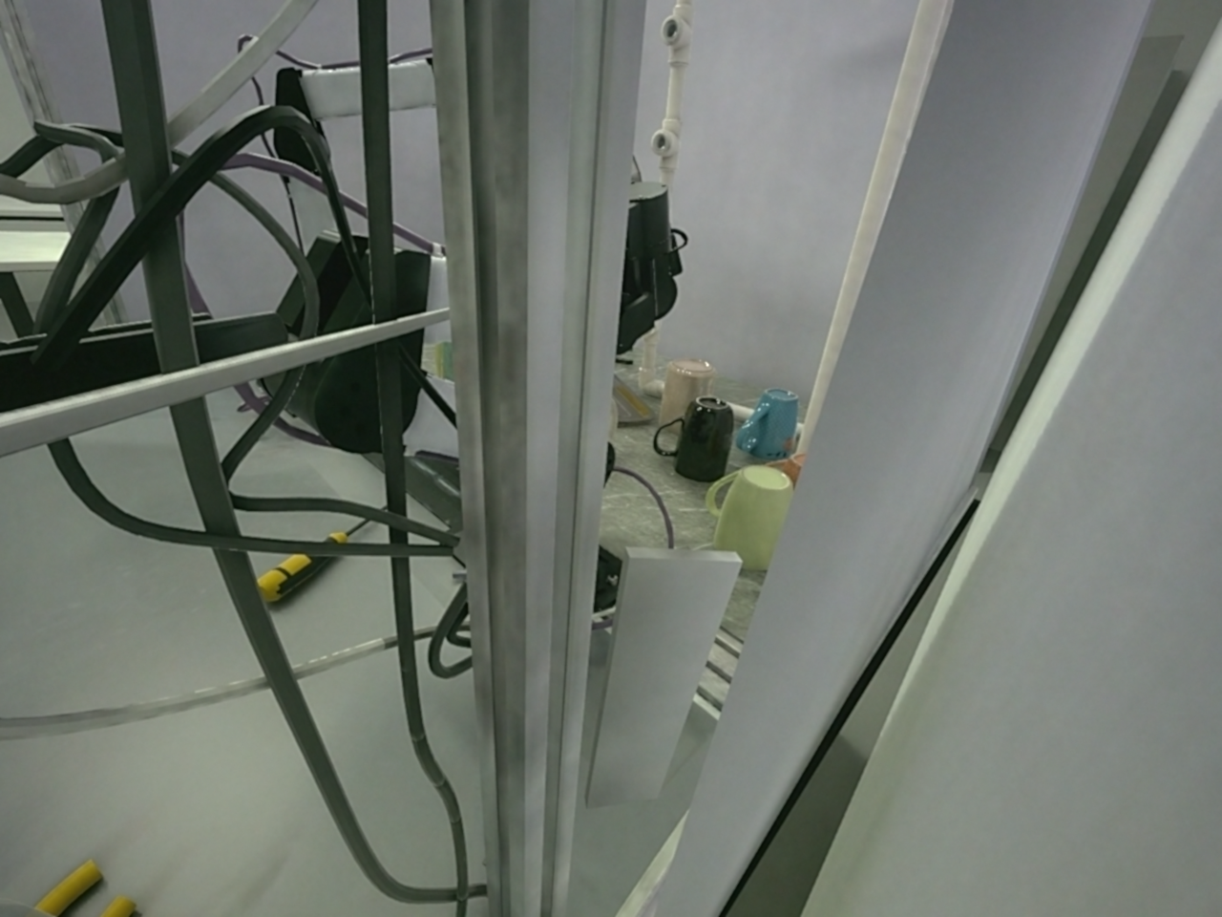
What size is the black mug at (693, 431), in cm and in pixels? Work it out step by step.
True size: about 12.3 cm
Endpoints: (686, 479), (699, 397)
Apparent size = sqrt((699 - 686)^2 + (479 - 397)^2) = 83 px
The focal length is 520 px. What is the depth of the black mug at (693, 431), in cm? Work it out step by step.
Distance = focal length * true size / apparent size = 520 * 12.3 / 83 = 77.1 cm
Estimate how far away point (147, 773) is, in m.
0.355
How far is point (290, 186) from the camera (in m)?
0.767
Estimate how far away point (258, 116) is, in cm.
9.0
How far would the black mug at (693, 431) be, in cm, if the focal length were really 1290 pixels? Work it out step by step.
Distance = focal length * true size / apparent size = 1290 * 12.3 / 83 = 191.2 cm
